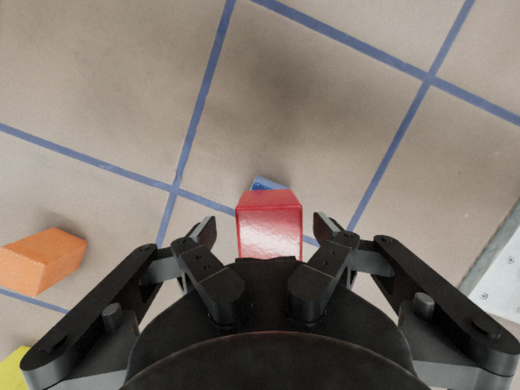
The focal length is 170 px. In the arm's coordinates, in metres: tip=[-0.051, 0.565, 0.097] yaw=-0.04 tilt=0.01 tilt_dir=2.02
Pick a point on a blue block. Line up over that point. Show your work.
Blue block: pixel (260, 184)
Spot straight below the gripper: (264, 213)
Gap right in the picture ≈ -0.002 m
Gap up in the picture ≈ 0.030 m
Picture right, in the arm's axes = (cos(yaw), sin(yaw)) = (cos(-0.04), sin(-0.04)) = (0.999, -0.040)
Picture up, in the arm's axes = (-sin(yaw), cos(yaw)) = (0.040, 0.999)
Move = gap right · picture right + gap up · picture up = -0.002 · (0.999, -0.040) + 0.030 · (0.040, 0.999) = (-0.001, 0.030) m
New position = tip + move = (-0.051, 0.565) + (-0.001, 0.030) = (-0.052, 0.595) m
Distance to move = √((-0.001)² + 0.030²) = 0.030 m
Lined up before the move (within 0.02 m)? 0.030 ≥ 0.02, so no
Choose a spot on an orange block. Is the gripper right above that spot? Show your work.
Orange block: pixel (61, 258)
Spot straight below the gripper: (264, 213)
Gap right in the picture ≈ -0.247 m
Gap up in the picture ≈ -0.055 m
Picture right, in the arm's axes = (cos(yaw), sin(yaw)) = (cos(-0.04), sin(-0.04)) = (0.999, -0.040)
Picture up, in the arm's axes = (-sin(yaw), cos(yaw)) = (0.040, 0.999)
Move = gap right · picture right + gap up · picture up = -0.247 · (0.999, -0.040) + (-0.055) · (0.040, 0.999) = (-0.249, -0.045) m
New position = tip + move = (-0.051, 0.565) + (-0.249, -0.045) = (-0.300, 0.520) m
Distance to move = √((-0.249)² + (-0.045)²) = 0.253 m
Lined up (within 0.02 m)? 0.253 ≥ 0.02, so no
